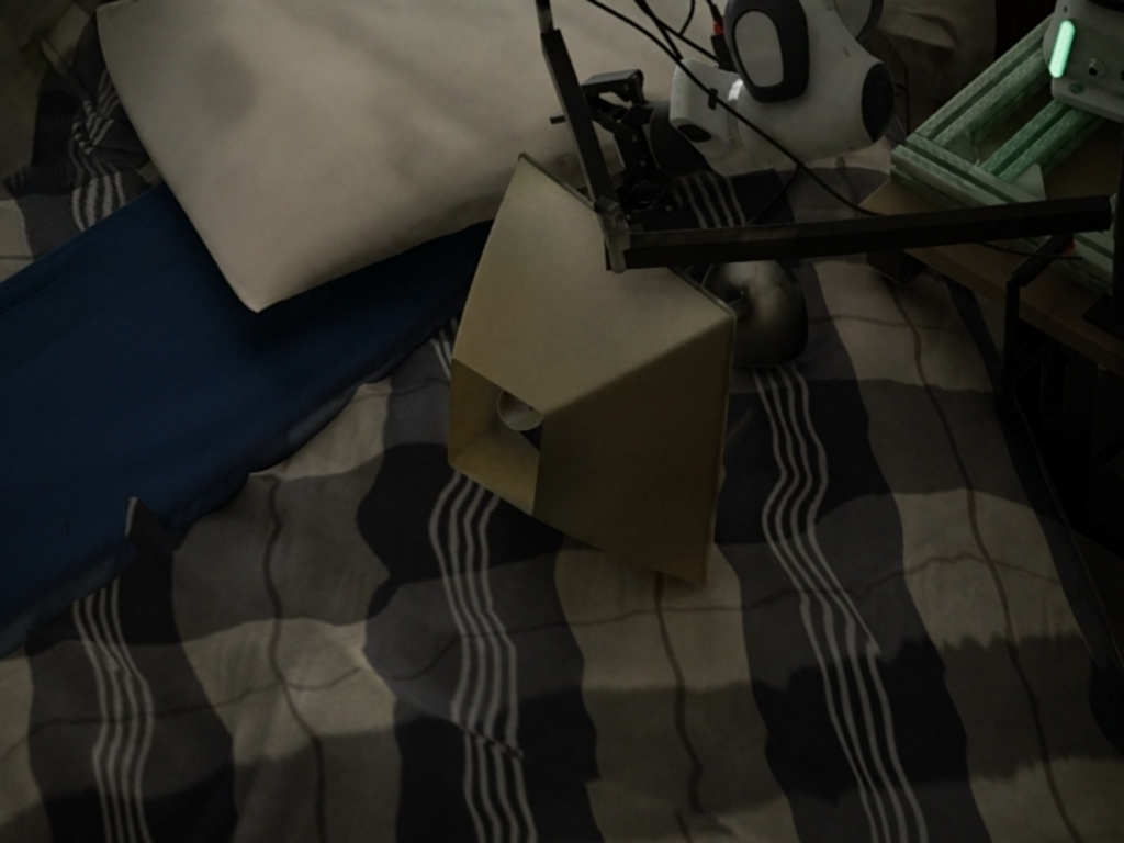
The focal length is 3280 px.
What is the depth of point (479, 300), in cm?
287.4
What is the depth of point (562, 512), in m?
2.867
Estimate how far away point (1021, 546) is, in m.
3.046
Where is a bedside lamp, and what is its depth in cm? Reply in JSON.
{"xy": [534, 323], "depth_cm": 284.5}
